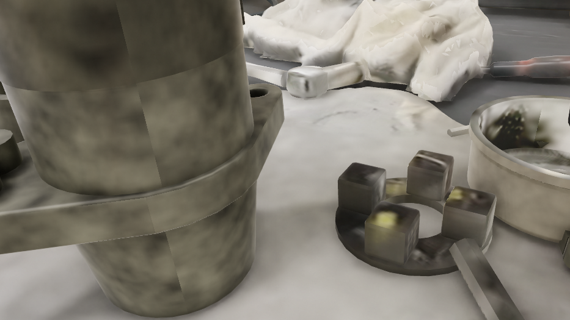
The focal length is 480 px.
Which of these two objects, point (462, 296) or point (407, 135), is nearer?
point (462, 296)

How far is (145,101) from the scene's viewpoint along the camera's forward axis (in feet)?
0.351

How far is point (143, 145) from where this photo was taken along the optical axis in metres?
0.111

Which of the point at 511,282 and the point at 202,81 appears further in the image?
the point at 511,282

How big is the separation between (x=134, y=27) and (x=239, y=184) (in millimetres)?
50

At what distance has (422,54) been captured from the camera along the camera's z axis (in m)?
0.277

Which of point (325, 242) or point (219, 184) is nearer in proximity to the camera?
point (219, 184)

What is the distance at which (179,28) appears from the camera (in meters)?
0.104

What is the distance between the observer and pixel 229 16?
0.116m

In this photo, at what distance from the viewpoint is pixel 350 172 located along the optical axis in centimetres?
17.7

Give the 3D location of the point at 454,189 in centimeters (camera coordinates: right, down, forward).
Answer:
(5.7, 1.0, 16.3)

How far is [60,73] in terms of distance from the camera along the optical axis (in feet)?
0.332

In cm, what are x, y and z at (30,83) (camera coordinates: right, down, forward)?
(-5.5, -1.7, 10.5)

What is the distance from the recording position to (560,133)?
197mm

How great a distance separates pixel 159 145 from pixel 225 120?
0.018 m

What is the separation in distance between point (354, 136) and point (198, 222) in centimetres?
12.6

